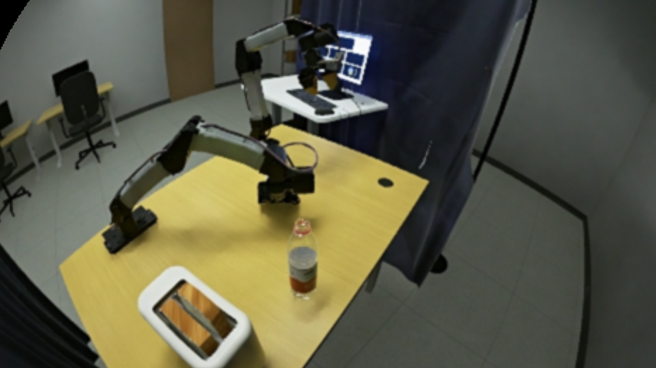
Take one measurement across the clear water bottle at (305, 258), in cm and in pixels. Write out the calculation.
Real span ≈ 5.6 cm
Edges: (288, 258), (317, 258)
Span in the image = 317 − 288 = 29 px
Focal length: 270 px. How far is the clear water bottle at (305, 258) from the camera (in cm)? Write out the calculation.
Depth = focal length × real span ÷ span in the image = 270 × 5.6 ÷ 29 = 52.1 cm
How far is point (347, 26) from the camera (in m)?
1.491
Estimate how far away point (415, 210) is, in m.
1.624
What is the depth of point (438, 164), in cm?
131.5
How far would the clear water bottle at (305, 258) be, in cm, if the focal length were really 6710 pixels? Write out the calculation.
Depth = focal length × real span ÷ span in the image = 6710 × 5.6 ÷ 29 = 1295.7 cm
